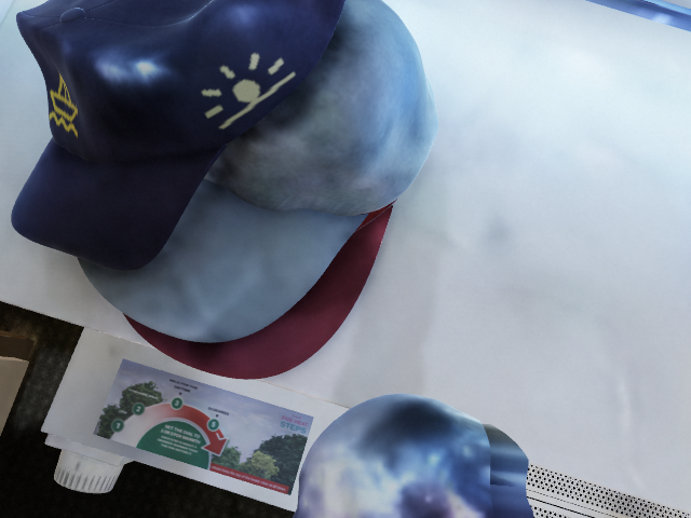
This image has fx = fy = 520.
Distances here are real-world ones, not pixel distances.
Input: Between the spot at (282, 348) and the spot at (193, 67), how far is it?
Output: 197 millimetres
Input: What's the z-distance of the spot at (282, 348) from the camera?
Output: 364 millimetres
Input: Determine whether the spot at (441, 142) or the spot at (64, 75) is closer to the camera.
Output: the spot at (64, 75)
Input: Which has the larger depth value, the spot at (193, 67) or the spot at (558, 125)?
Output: the spot at (558, 125)
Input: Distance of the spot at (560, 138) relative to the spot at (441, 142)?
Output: 99 millimetres
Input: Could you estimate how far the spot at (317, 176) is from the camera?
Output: 301 millimetres
